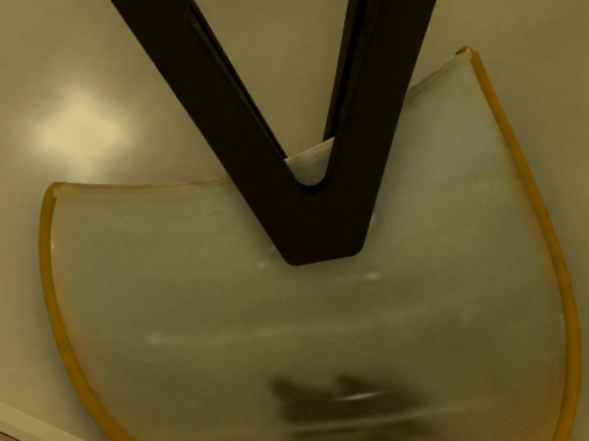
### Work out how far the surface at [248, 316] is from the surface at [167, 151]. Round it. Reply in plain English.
About 6 cm apart.

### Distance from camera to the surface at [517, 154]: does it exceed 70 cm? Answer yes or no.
no

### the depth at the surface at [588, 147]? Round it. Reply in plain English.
60 cm or so.

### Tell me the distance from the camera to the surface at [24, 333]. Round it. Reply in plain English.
The depth is 58 cm.

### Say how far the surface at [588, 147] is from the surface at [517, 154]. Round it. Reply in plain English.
That's roughly 4 cm.

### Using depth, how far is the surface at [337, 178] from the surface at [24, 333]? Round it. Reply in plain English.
Best guess: 7 cm.

